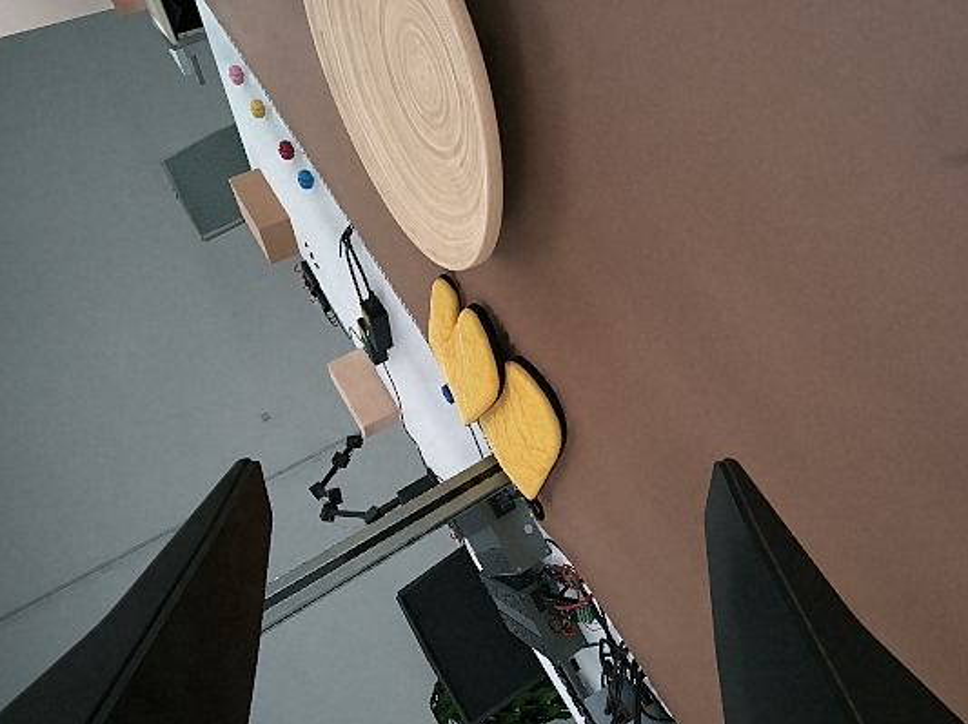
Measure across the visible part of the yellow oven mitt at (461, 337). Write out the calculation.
Physical size: about 15.0 cm
Edges: (436, 279), (492, 406)
Apparent size = sqrt((492 - 436)^2 + (406 - 279)^2) = 139 px
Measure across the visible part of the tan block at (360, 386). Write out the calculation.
Physical size: about 19.2 cm
Edges: (343, 355), (384, 428)
Apparent size = sqrt((384 - 343)^2 + (428 - 355)^2) = 84 px
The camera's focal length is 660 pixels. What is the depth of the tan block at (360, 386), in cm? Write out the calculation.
Depth = focal length * physical size / apparent size = 660 * 19.2 / 84 = 150.9 cm
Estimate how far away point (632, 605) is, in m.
0.691
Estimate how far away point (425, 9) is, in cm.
44.9
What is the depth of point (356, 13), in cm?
54.2
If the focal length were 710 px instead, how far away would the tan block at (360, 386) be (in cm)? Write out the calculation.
Depth = focal length * physical size / apparent size = 710 * 19.2 / 84 = 162.3 cm
